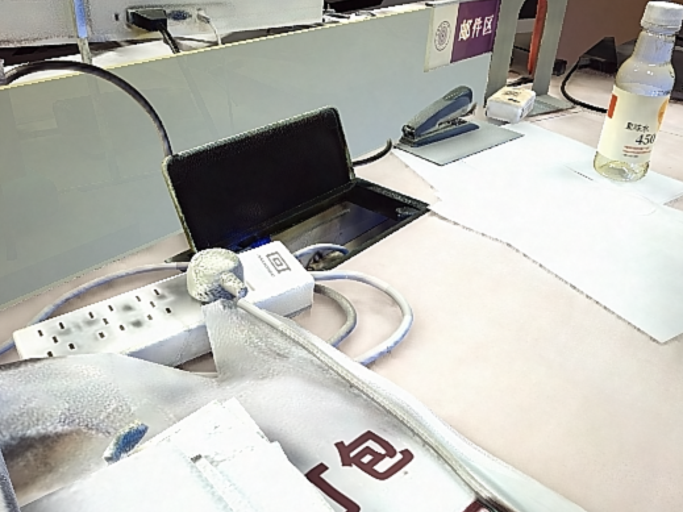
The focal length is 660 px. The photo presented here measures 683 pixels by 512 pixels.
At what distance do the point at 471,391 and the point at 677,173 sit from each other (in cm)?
54.3

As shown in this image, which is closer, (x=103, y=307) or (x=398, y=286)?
(x=103, y=307)

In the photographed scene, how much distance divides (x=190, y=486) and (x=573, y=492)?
9.20 inches

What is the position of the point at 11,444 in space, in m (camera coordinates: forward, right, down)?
(0.346, -0.170, 0.097)

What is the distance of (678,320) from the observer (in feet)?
1.776

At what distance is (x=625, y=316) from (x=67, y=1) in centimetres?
60.3

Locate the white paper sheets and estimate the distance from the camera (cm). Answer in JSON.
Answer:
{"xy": [644, 246], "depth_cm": 65.0}

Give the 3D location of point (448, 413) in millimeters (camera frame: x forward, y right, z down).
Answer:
(438, 72, 106)

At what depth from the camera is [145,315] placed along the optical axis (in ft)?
1.469

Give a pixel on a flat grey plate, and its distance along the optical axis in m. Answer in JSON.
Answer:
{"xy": [474, 138], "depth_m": 0.884}

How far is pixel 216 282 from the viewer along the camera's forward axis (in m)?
0.442

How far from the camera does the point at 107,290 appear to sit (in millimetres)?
543

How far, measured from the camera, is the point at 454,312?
54.0 cm

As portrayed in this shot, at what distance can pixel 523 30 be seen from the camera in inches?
60.89

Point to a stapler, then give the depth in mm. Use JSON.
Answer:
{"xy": [423, 129], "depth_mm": 843}

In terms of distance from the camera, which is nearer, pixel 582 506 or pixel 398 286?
pixel 582 506

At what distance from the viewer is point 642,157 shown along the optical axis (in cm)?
77.1

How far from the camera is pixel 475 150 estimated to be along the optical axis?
847mm

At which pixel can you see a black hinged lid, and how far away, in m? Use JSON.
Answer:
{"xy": [213, 215], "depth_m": 0.605}

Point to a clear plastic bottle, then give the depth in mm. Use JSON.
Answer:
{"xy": [632, 128], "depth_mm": 753}

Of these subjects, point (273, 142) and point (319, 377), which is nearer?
point (319, 377)

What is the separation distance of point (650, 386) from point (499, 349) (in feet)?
0.364
